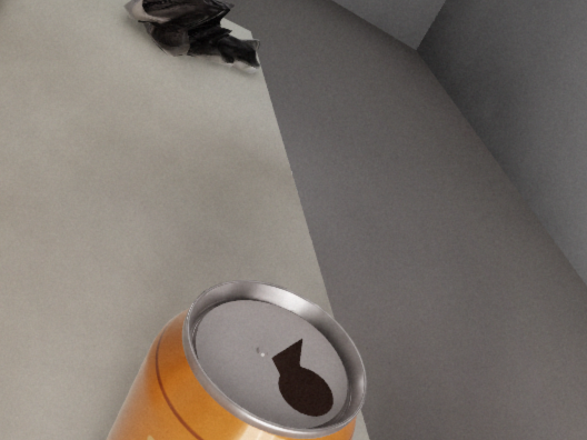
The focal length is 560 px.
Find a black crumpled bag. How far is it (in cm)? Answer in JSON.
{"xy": [183, 10], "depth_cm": 55.9}
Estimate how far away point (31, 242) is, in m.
0.29
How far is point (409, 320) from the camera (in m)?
1.99
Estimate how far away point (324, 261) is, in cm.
196.9
